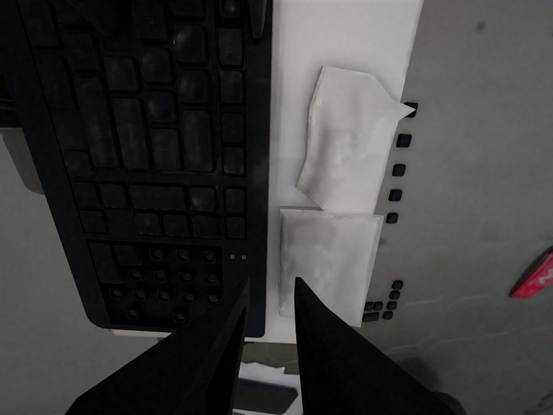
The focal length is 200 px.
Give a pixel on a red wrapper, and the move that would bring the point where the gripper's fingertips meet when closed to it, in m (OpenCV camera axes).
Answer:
[533, 285], offset (0.528, 0.116, 0.303)

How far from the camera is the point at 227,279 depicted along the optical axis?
0.485 feet

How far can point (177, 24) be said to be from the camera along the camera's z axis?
101 millimetres

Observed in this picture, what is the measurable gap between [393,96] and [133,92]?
14.7 cm

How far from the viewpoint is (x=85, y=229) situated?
13.9 centimetres

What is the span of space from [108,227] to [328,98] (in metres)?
0.165

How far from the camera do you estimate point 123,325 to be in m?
0.167

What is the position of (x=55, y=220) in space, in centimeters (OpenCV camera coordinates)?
(-15.2, 0.9, 13.9)

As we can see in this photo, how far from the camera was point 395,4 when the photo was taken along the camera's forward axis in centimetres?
10.5

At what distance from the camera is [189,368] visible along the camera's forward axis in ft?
0.142

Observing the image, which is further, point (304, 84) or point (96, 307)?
point (96, 307)

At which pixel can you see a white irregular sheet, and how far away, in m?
(349, 115), 0.117 m

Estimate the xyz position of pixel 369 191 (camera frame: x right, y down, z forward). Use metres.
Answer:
(0.060, -0.011, 0.130)

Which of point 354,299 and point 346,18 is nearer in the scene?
point 346,18

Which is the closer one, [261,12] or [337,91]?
[261,12]

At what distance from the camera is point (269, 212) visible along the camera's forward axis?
0.145 meters

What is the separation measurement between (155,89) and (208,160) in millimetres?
46

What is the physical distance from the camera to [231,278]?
147 millimetres

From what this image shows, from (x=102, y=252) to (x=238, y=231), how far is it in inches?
3.95
